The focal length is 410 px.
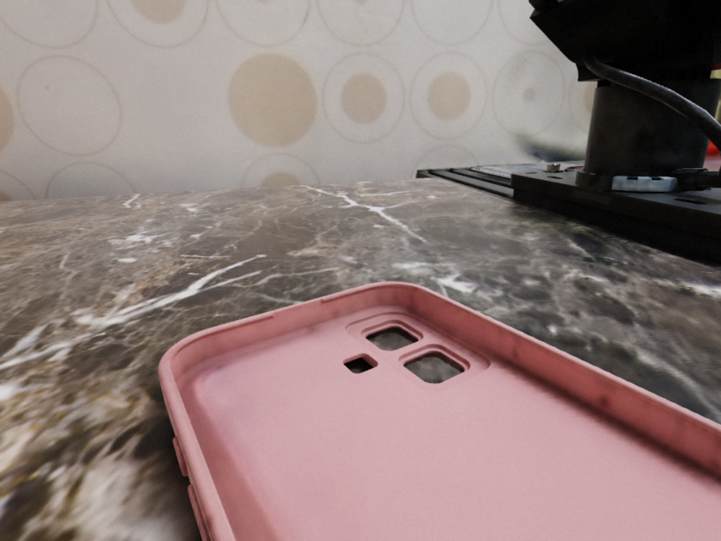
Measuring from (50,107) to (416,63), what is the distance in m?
0.427

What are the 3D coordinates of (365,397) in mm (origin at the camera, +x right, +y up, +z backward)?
(1, -28, -89)

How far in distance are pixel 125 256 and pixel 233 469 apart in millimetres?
178

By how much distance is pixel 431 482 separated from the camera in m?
0.068

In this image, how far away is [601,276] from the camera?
16.4cm

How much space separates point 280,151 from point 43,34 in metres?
0.271

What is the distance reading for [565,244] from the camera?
0.677ft

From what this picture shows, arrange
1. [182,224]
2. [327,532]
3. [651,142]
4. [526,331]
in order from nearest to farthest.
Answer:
[327,532], [526,331], [651,142], [182,224]

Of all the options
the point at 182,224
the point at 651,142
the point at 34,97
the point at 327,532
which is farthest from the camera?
the point at 34,97

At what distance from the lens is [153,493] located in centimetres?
7.3

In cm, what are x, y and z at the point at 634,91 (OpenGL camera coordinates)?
(14.9, 9.7, -22.1)

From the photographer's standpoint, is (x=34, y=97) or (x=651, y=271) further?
(x=34, y=97)

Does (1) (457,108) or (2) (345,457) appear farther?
(1) (457,108)

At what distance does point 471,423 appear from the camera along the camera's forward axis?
8.1 cm

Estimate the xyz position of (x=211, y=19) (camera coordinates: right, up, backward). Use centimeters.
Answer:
(-16.8, 28.3, -46.4)

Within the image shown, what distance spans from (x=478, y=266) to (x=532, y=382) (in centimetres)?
9.3

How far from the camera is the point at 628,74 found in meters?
0.203

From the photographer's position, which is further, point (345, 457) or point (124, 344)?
point (124, 344)

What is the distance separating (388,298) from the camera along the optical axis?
0.421 feet

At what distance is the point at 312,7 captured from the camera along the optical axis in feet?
1.562

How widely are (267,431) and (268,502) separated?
0.016 m

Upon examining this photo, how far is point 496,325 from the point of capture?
0.100 m
